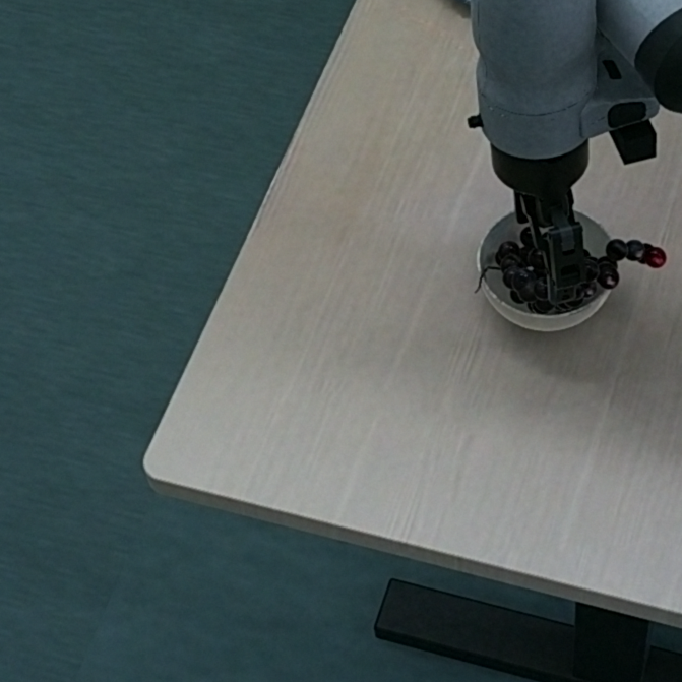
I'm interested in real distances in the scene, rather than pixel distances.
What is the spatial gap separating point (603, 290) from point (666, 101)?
0.303 m

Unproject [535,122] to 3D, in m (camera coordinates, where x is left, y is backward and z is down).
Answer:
(-0.139, -1.266, -0.157)

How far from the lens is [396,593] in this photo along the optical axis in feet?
7.004

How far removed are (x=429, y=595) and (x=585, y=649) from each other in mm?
228

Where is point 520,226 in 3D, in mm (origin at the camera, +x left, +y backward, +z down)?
(-154, -1514, -98)

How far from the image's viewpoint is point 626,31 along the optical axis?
1.211m

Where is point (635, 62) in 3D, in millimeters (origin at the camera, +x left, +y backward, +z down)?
(-204, -1213, -192)

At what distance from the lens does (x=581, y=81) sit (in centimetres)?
125.7

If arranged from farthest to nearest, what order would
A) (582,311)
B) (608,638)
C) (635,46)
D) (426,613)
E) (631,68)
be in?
(426,613) > (608,638) > (582,311) > (631,68) > (635,46)

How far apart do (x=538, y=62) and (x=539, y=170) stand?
115mm

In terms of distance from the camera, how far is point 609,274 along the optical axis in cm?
142.9

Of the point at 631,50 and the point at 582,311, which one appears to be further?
the point at 582,311

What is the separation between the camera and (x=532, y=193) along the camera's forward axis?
52.56 inches

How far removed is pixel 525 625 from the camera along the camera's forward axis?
6.882 ft

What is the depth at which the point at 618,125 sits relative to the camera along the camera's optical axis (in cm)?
129.9

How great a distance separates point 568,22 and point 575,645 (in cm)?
96.2

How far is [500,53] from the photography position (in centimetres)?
122.4

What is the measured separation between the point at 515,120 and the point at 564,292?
183 mm

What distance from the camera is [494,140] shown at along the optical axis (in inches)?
51.29

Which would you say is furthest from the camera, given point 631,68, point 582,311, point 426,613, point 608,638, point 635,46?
point 426,613

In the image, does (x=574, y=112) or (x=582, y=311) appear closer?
(x=574, y=112)

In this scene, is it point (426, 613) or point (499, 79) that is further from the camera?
point (426, 613)

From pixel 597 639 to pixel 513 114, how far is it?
85.3 centimetres
